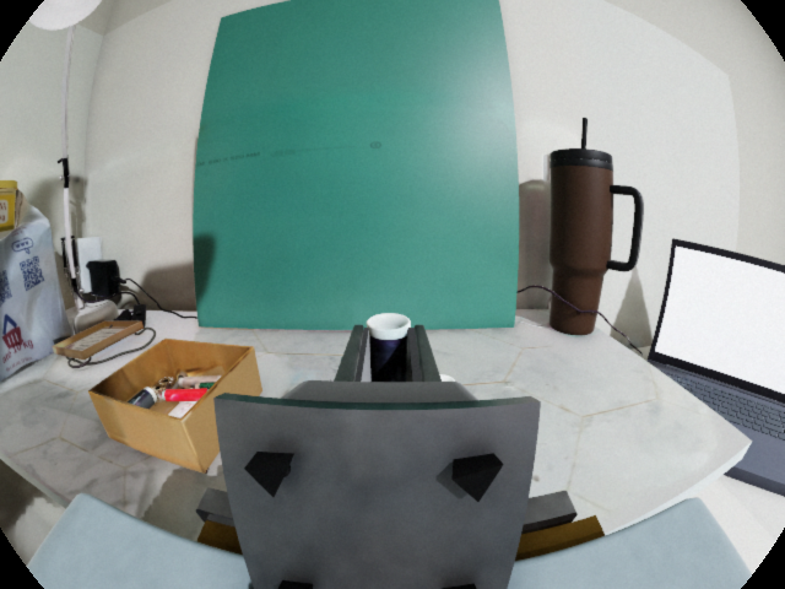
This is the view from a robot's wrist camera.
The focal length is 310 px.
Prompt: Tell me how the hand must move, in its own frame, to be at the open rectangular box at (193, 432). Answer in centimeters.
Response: 13.8 cm to the left, 7.8 cm down and 1.0 cm forward from the fingertips.

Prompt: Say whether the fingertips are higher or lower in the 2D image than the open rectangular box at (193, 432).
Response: In the 2D image, the fingertips appear higher than the open rectangular box at (193, 432).

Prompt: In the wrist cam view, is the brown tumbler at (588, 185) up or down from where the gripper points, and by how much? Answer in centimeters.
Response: Shift 8.9 cm up to line up.

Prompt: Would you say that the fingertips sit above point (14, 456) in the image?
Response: Yes.

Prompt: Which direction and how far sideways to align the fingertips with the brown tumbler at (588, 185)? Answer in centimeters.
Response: Just about 26.3 cm to the right.

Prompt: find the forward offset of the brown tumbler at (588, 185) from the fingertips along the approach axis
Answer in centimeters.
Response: Close to 25.4 cm.

